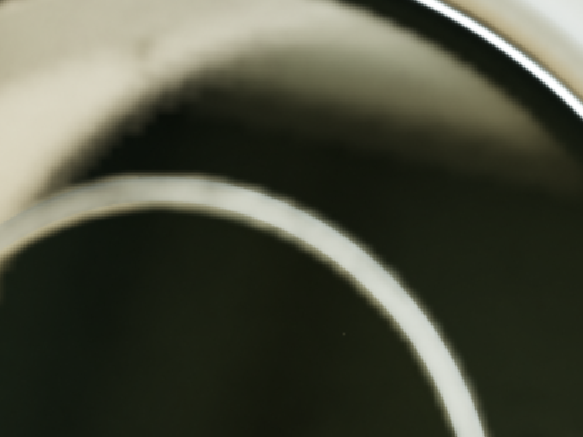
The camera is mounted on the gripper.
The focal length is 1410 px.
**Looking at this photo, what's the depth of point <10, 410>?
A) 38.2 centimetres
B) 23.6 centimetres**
B)

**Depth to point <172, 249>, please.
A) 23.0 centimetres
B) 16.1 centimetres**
A)

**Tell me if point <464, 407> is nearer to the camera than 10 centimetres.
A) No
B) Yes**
A)

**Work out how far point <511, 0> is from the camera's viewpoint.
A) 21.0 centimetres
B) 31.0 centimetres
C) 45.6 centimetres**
A)

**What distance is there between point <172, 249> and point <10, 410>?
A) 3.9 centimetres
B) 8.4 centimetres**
A)

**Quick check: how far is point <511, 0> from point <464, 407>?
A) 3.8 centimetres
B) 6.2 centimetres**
B)

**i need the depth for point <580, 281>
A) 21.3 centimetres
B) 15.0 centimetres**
A)

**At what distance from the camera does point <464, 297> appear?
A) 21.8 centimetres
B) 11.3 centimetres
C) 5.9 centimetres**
A)

